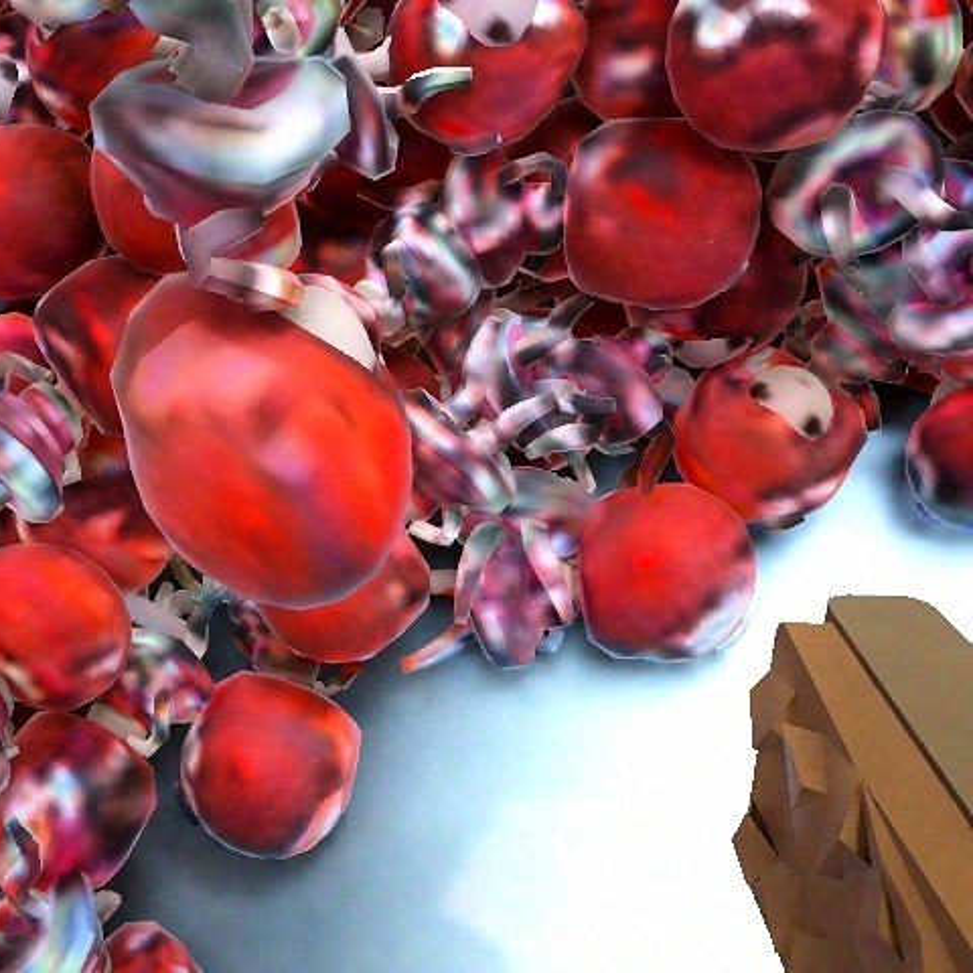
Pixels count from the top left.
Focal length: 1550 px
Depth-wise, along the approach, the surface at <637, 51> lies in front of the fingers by 11.0 cm.
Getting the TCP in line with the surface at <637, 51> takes 3.3 cm to the right and 1.7 cm up.
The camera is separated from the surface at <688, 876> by 18.0 cm.
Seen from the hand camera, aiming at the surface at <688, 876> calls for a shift down.
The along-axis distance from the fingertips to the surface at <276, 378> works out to 2.3 cm.
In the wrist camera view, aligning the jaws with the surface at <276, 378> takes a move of 0.2 cm to the left and 0.9 cm up.
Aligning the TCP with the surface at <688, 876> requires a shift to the right.
